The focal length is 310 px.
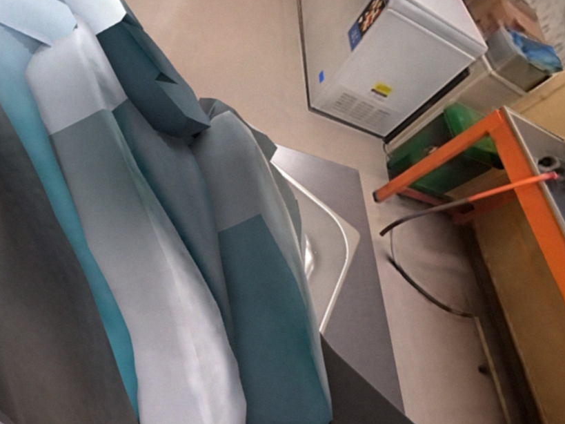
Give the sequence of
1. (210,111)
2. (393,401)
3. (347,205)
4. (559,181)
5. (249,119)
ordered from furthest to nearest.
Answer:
(249,119), (559,181), (347,205), (393,401), (210,111)

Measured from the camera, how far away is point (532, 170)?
4.415ft

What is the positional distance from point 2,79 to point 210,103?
0.138ft

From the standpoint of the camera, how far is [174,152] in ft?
0.186

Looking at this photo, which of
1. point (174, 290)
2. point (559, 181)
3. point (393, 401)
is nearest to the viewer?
point (174, 290)

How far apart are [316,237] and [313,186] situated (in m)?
0.130

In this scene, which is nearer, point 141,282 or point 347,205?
point 141,282

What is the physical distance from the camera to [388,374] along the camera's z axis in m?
0.512

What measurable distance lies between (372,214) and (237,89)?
1136mm

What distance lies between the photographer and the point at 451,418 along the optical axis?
1.579 m

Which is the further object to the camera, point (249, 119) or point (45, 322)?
point (249, 119)

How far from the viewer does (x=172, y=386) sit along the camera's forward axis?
1.62 inches

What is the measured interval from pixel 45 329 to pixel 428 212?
1.694 meters

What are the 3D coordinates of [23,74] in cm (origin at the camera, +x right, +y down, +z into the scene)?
(-3.6, -1.9, 4.2)

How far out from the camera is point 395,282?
5.967ft

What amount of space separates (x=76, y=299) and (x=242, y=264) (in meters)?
0.027

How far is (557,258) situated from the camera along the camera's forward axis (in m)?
1.206

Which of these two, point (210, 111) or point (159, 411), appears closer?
point (159, 411)

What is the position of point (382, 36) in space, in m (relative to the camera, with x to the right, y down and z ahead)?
(0.532, -0.943, 1.709)

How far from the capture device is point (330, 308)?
0.426 meters

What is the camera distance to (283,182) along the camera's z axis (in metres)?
0.091

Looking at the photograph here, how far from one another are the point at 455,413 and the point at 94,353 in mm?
2043

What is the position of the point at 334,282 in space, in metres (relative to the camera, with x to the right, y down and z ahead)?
(0.073, 0.101, 0.458)
